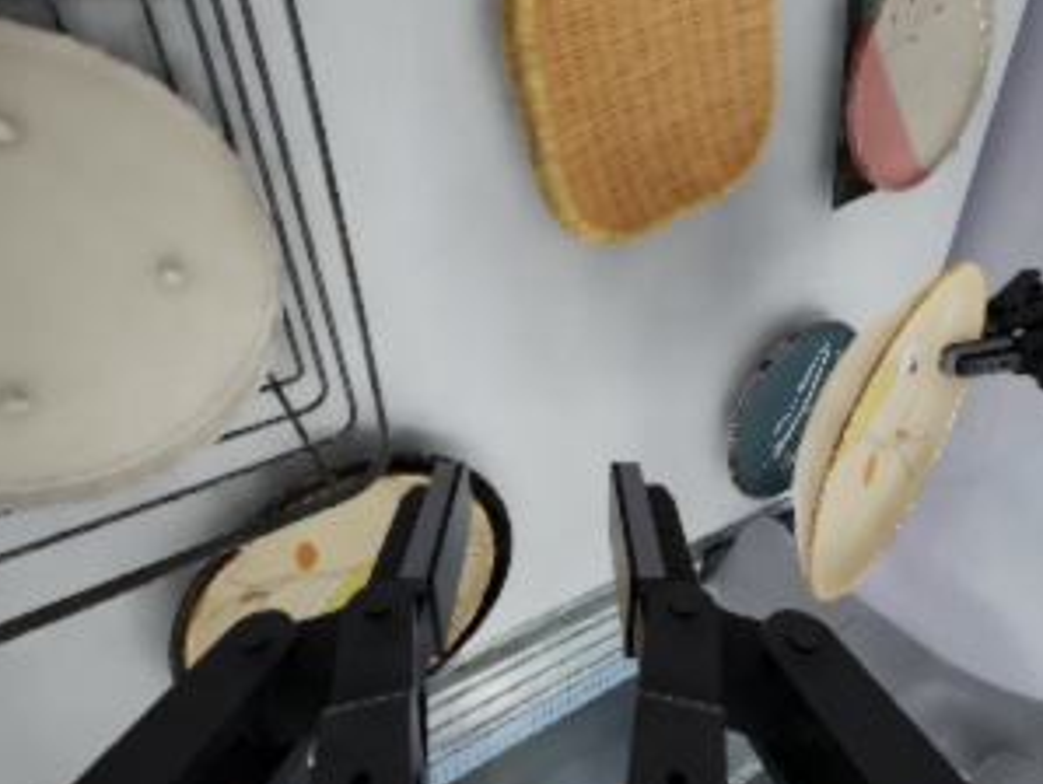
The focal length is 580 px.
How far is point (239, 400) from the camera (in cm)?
28.2
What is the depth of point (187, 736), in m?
0.080
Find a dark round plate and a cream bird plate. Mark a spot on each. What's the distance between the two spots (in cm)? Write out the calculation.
Dark round plate: at (498, 526), depth ≈ 45.2 cm
Cream bird plate: at (904, 407), depth ≈ 37.5 cm
Gap across the image ≈ 29.0 cm
Depth gap = 45.2 - 37.5 = 7.7 cm
Total distance = √(gap across the image² + depth gap²) = √(29.0² + 7.7²) = 30.0 cm
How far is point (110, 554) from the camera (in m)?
0.330
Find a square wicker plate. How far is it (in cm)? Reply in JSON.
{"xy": [666, 33], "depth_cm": 37.9}
